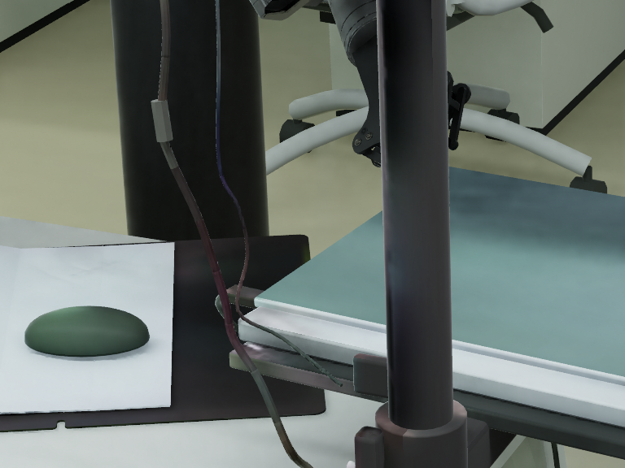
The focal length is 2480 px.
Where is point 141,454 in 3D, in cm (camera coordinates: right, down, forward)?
(-11.9, 15.4, 172.4)

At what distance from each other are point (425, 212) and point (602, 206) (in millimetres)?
358

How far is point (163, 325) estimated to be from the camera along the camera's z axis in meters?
1.91

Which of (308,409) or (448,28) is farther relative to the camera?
(448,28)

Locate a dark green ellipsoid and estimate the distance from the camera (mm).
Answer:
[117,329], 1852 mm

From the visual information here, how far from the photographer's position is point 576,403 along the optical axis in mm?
1464

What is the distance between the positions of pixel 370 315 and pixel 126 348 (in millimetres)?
329

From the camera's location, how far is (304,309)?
5.238 ft

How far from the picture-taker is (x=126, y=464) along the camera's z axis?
1712 millimetres

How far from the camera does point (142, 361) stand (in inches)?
72.87

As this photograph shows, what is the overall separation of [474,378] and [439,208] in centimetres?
15.8

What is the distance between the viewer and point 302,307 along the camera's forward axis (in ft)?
5.24

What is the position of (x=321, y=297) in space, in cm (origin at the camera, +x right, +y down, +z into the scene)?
(0.6, 4.1, 160.9)

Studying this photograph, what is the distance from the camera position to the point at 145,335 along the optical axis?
186.2cm

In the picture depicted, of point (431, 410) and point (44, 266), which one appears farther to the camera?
point (44, 266)

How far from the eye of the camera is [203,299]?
1.95 meters

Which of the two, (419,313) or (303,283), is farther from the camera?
(303,283)

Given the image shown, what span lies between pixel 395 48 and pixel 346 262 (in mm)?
337
